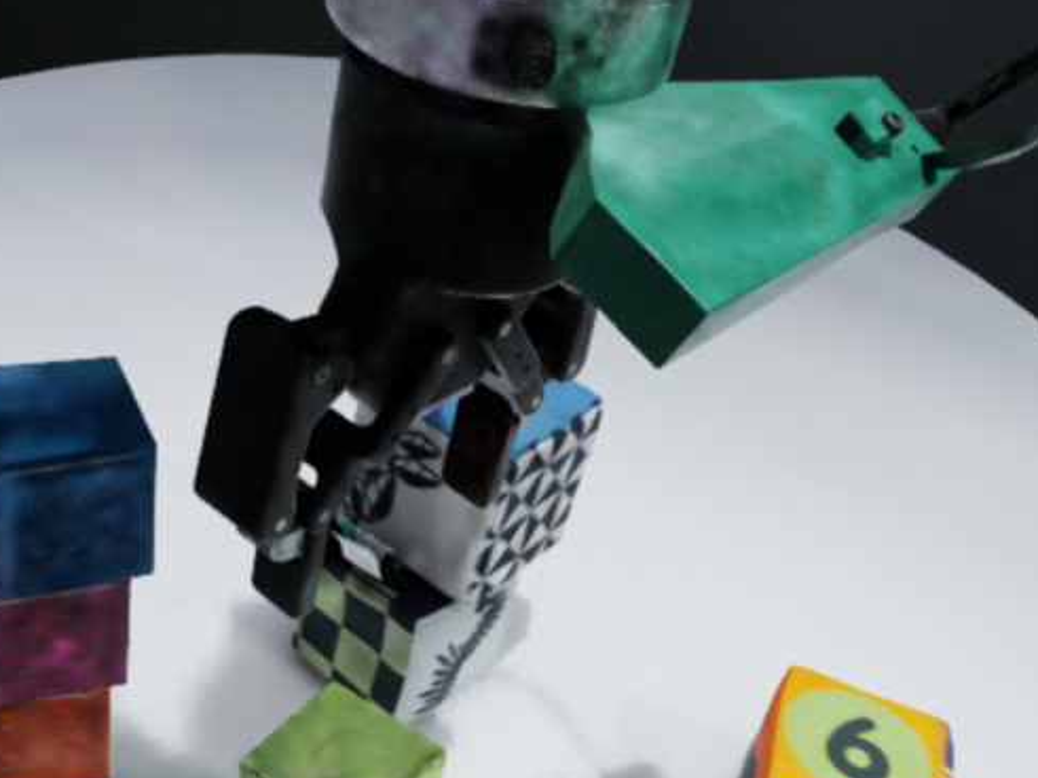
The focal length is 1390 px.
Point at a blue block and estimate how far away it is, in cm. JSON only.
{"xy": [94, 461], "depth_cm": 43.0}
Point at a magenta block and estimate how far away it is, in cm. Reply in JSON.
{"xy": [56, 633], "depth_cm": 47.7}
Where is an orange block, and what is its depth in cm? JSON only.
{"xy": [24, 749], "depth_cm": 51.6}
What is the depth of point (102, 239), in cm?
92.7
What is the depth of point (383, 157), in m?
0.336
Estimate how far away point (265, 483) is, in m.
0.360
